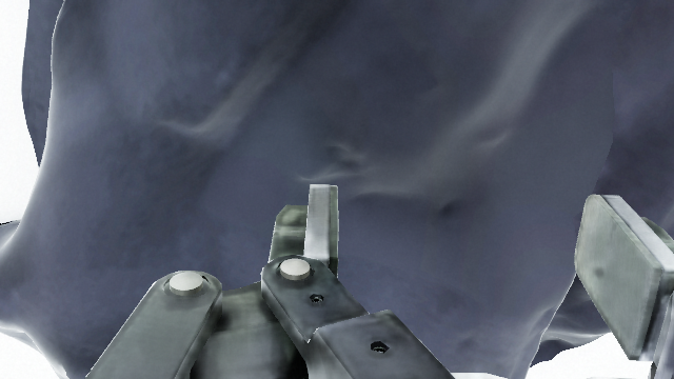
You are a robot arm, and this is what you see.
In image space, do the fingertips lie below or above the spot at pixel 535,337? Above
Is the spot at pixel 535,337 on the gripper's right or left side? Right
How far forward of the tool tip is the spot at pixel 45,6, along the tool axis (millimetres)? Approximately 82 mm
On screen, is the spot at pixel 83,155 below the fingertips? No
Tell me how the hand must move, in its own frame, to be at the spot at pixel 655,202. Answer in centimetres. 8.3 cm right, 2.7 cm down, 6.4 cm forward
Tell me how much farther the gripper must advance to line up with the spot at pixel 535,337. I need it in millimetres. Approximately 88 mm
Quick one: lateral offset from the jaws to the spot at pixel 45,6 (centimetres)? 12.7 cm left
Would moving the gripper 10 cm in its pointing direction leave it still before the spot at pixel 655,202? No
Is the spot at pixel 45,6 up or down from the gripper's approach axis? Up
